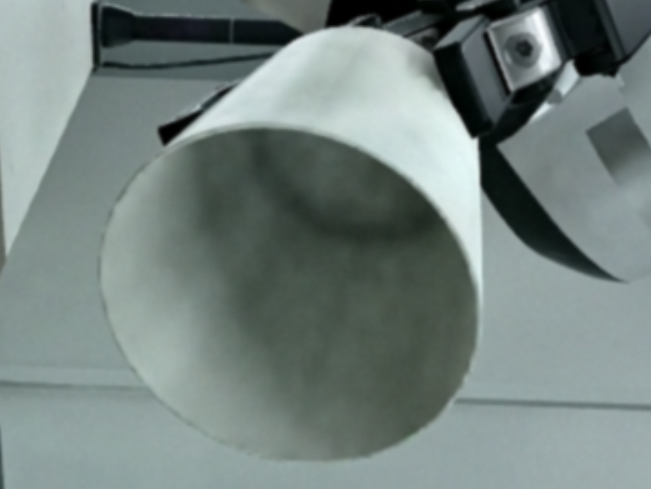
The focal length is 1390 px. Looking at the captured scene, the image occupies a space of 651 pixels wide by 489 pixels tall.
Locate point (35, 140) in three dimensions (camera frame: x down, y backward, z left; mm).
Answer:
(-88, -1175, 247)

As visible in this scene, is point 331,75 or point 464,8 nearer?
point 331,75

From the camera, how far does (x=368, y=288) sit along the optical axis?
0.333 metres

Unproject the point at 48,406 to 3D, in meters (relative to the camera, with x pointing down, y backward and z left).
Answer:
(0.226, -1.954, 0.388)

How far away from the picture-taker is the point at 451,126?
0.294 m

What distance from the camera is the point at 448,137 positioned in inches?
11.26

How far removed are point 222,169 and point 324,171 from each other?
29mm

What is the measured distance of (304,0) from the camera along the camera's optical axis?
19.43 inches

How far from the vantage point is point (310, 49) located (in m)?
0.304

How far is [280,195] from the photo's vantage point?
350mm

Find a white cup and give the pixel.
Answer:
[357, 164]

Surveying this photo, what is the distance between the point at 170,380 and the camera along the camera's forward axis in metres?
0.291

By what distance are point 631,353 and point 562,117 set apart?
1.652 meters

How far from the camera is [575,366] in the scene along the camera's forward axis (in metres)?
2.099

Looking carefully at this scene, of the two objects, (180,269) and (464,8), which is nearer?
(180,269)

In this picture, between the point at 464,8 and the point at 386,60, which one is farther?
the point at 464,8

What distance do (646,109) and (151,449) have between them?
1.433 meters

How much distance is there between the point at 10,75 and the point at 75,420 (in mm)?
941
